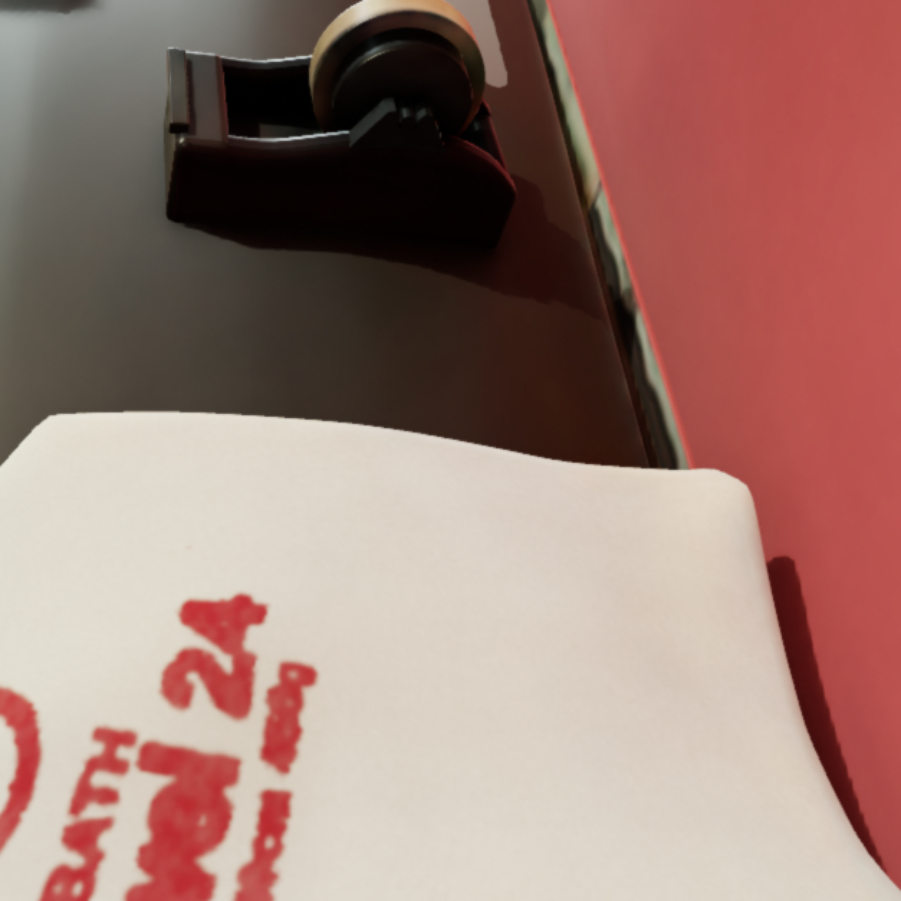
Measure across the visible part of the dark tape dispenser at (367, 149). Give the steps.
True size ≈ 18.5 cm
Opposite edges: (164, 132), (504, 161)
Size in pixels = sqrt((504 - 164)^2 + (161 - 132)^2) = 341 px
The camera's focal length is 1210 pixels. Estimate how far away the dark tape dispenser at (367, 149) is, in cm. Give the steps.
Distance = focal length * true size / size in pixels = 1210 * 18.5 / 341 = 65.6 cm
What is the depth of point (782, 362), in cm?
54.6
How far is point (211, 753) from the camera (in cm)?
38.4
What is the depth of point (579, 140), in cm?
83.8
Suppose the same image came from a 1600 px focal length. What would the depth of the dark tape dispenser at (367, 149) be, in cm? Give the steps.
Distance = focal length * true size / size in pixels = 1600 * 18.5 / 341 = 86.8 cm
